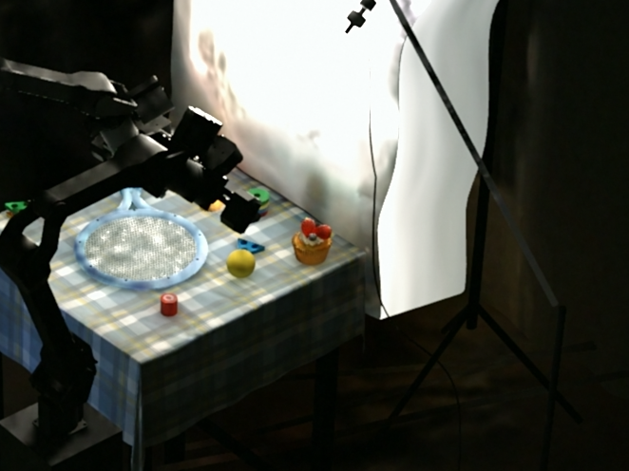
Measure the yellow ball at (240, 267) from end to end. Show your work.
Real size ~ 4.8 cm
Edge pixels: (240, 249), (240, 278)
Size in pixels = 278 - 249 = 29 px
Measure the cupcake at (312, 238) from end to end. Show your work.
Real size ~ 7.5 cm
Edge pixels: (303, 263), (318, 223)
Size in pixels = sqrt((318 - 303)**2 + (263 - 223)**2) = 43 px
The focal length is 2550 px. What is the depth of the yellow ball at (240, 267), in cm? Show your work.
Distance from the camera = focal length * real size / size in pixels = 2550 * 4.8 / 29 = 422.1 cm
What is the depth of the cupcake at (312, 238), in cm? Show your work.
Distance from the camera = focal length * real size / size in pixels = 2550 * 7.5 / 43 = 444.8 cm
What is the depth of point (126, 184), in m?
3.84
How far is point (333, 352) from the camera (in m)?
4.56
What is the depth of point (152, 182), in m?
3.86
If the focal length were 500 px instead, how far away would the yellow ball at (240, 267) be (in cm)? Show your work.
Distance from the camera = focal length * real size / size in pixels = 500 * 4.8 / 29 = 82.8 cm
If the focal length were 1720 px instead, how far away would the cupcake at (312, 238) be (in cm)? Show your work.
Distance from the camera = focal length * real size / size in pixels = 1720 * 7.5 / 43 = 300.0 cm
